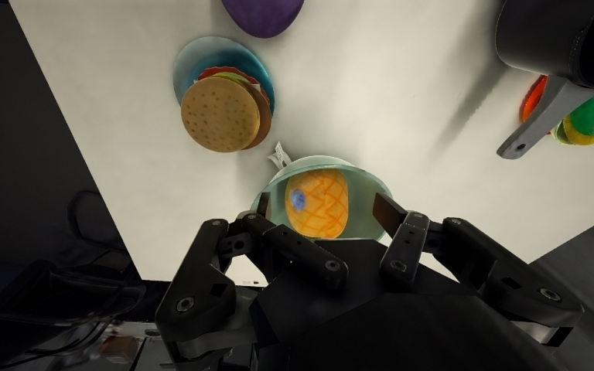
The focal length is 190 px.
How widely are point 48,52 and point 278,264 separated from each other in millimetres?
299

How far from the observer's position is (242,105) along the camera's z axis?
0.162m

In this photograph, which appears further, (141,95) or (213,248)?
(141,95)

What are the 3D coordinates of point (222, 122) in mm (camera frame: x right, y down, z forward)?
(-63, -53, 163)

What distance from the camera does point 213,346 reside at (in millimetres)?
65

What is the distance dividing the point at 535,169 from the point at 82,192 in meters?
1.933

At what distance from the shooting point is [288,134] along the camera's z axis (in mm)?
249

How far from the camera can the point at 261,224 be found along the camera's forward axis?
10.5 centimetres

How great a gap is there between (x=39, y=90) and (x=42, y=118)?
15.2cm

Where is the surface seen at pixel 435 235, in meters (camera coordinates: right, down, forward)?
(0.080, 0.029, 0.112)

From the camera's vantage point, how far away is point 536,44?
15.9cm

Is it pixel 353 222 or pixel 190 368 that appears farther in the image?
pixel 353 222

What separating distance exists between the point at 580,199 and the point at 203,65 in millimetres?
649

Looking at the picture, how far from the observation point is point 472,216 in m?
0.366

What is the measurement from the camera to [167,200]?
1.001ft

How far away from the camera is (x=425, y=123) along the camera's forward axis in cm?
24.9

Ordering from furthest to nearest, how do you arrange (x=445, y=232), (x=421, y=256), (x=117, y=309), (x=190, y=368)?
(x=117, y=309), (x=421, y=256), (x=445, y=232), (x=190, y=368)
